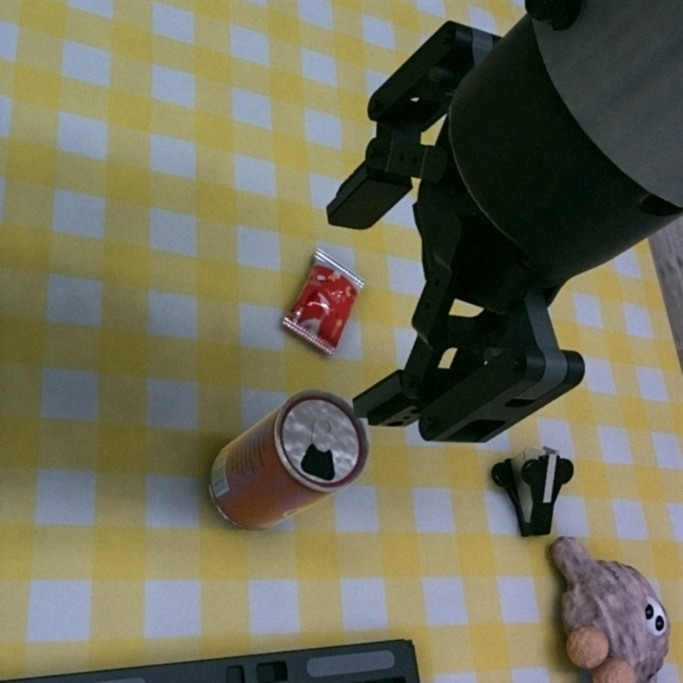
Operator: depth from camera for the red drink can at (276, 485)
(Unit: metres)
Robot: 0.429
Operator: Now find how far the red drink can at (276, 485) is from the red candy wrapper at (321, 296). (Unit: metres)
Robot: 0.156
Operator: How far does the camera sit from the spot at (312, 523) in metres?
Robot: 0.508
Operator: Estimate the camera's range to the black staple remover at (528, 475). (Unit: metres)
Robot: 0.560
